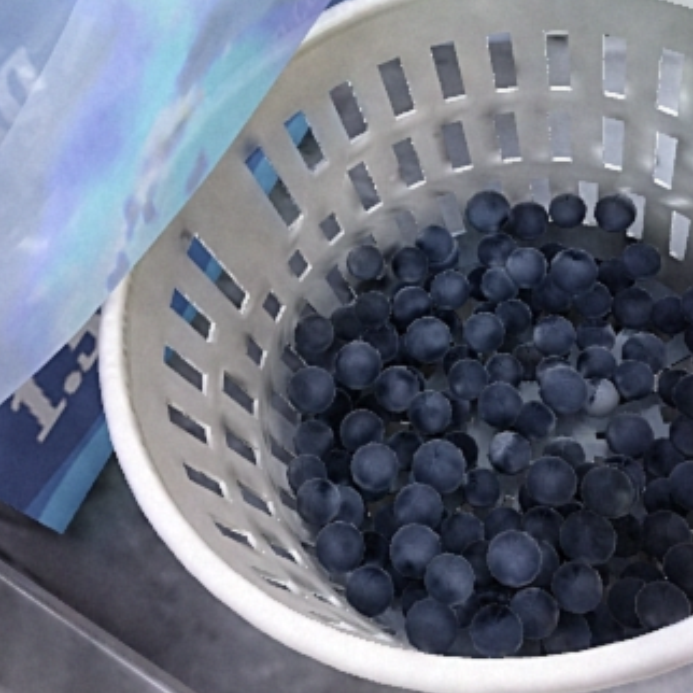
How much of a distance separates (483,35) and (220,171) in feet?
0.275

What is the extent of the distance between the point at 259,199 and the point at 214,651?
144mm

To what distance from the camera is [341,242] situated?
29.4 centimetres

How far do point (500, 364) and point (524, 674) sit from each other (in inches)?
5.91

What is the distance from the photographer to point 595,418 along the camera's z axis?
29.2 cm

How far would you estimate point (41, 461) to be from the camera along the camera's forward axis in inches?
12.13

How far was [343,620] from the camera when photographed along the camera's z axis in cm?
21.0

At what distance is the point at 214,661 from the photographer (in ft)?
0.972

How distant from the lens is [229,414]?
0.253m

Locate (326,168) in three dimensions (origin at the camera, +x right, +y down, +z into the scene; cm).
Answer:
(-0.6, -5.5, 27.1)

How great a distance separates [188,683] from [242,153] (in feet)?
0.545

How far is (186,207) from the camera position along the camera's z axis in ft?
0.775

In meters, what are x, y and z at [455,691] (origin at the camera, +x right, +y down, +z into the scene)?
(0.018, 0.055, 0.155)

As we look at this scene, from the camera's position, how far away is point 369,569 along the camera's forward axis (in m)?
0.249
